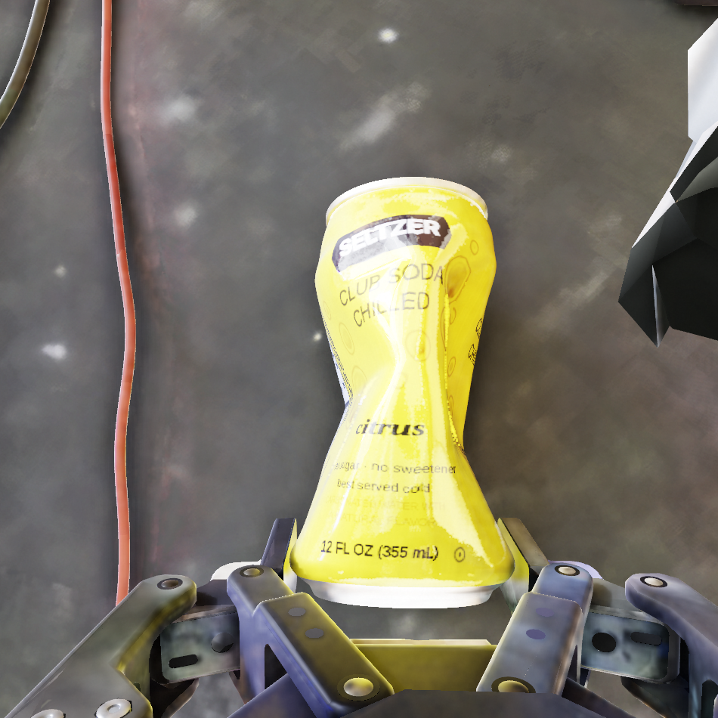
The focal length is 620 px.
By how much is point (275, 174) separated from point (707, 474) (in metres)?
0.199

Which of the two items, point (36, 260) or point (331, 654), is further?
point (36, 260)

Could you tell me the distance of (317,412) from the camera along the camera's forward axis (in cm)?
22.9

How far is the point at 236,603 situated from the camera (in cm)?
14.2

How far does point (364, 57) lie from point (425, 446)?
18.1 cm

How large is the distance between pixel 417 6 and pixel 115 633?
0.256 meters

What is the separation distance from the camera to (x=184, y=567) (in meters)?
0.219

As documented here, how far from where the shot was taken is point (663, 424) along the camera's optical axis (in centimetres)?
23.0

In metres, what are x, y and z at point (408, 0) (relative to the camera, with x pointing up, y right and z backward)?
(0.152, 0.021, -0.259)

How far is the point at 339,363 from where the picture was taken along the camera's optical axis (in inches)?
7.99

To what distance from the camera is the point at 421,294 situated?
157 mm

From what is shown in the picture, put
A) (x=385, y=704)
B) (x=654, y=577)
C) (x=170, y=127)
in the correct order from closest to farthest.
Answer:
(x=385, y=704)
(x=654, y=577)
(x=170, y=127)

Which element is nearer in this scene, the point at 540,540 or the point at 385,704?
the point at 385,704

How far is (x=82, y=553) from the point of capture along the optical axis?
219mm

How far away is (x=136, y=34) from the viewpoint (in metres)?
0.255

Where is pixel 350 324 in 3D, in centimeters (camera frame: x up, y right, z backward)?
(1.0, -0.3, -17.6)

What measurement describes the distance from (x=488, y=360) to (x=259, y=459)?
93 mm
